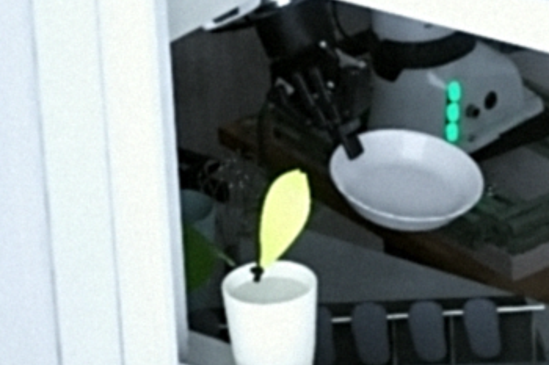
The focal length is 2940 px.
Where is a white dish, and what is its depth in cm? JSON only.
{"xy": [436, 187], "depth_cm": 298.5}
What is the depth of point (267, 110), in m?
3.900
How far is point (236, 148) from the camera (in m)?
3.838
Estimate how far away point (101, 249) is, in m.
2.293
